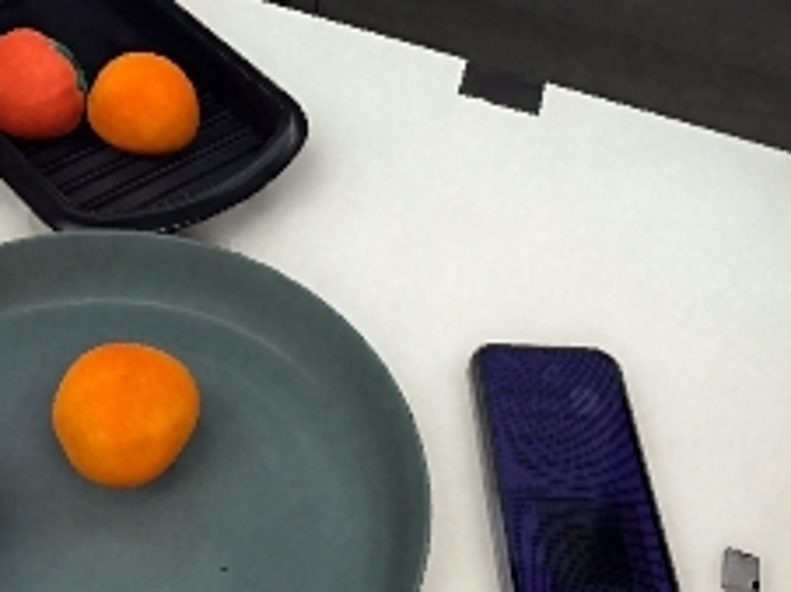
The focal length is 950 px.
The orange toy near (141, 418) is approximately 5.3cm in width.
The phone near (554, 586) sits 37.1cm from the camera.
Between the phone near (554, 586) and the orange toy near (141, 418), the distance is 17.3cm.
Relative to the camera, the orange toy near (141, 418) sits at a depth of 35.5cm.
